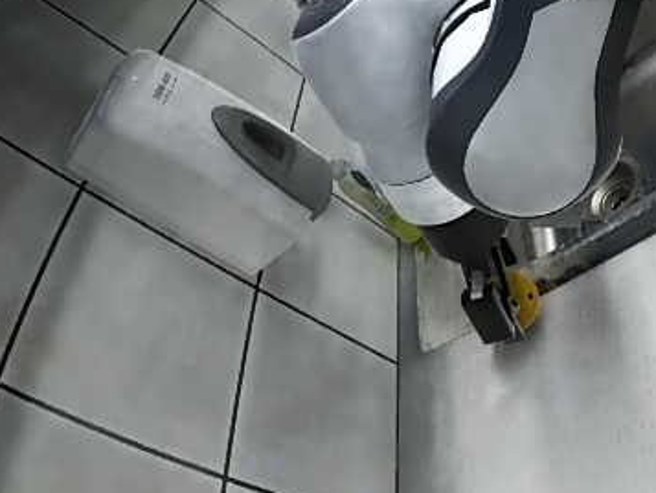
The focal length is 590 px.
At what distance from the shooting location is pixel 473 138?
26.4 cm

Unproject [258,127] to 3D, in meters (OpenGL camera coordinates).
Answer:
(-0.067, 0.112, -0.553)

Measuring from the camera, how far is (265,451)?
1.659 feet

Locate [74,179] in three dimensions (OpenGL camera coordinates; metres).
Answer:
(-0.233, 0.063, -0.512)

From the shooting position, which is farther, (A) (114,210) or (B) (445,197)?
(A) (114,210)

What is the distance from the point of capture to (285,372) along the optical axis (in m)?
0.57

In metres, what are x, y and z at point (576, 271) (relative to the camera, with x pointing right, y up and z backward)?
(0.237, -0.022, -0.535)

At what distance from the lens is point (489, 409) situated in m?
0.54

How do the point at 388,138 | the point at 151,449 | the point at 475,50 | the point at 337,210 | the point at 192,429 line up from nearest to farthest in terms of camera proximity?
the point at 475,50 → the point at 388,138 → the point at 151,449 → the point at 192,429 → the point at 337,210

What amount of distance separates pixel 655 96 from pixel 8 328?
81.5 cm

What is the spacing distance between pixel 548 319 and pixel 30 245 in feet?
1.54

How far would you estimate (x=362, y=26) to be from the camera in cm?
32.1

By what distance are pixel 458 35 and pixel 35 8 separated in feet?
1.65

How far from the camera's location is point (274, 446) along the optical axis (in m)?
0.52

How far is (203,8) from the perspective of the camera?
30.82 inches

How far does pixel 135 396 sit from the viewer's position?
0.45 meters

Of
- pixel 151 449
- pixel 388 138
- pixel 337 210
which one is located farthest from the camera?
pixel 337 210

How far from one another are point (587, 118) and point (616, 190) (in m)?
0.59

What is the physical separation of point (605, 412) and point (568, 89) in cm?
31.1

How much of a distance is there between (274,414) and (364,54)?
342mm

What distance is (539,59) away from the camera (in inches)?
9.17

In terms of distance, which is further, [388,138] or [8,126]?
[8,126]
